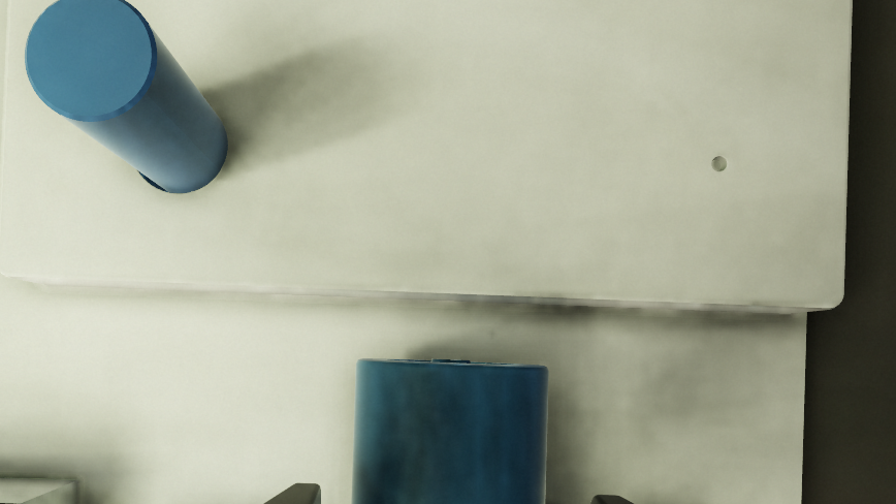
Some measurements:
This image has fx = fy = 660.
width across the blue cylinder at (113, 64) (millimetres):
15
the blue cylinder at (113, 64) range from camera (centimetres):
8
